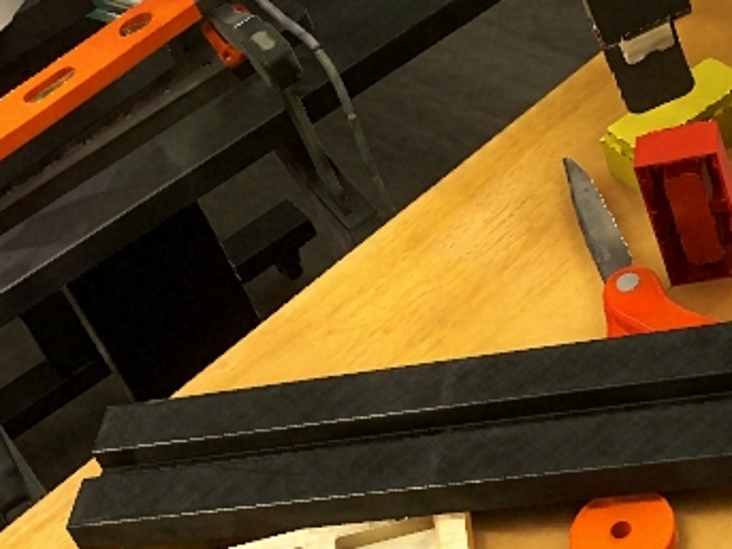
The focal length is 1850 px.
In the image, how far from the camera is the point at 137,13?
99.3 centimetres

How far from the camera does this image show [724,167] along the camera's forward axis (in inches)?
27.68

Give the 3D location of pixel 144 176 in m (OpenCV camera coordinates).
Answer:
(-0.115, -0.051, 0.954)

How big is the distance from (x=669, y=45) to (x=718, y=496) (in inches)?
7.68

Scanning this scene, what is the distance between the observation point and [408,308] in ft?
2.57

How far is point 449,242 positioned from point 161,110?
0.23 meters

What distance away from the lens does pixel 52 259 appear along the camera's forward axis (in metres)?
0.93

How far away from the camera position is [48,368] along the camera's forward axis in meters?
2.12

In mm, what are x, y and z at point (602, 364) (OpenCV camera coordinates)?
(86, 33, 678)

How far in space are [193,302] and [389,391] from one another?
388 mm

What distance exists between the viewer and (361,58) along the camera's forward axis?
964 mm

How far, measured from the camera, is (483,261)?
2.592 ft

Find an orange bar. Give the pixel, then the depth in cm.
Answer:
(99,63), 96.7 cm

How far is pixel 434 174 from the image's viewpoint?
231.1cm
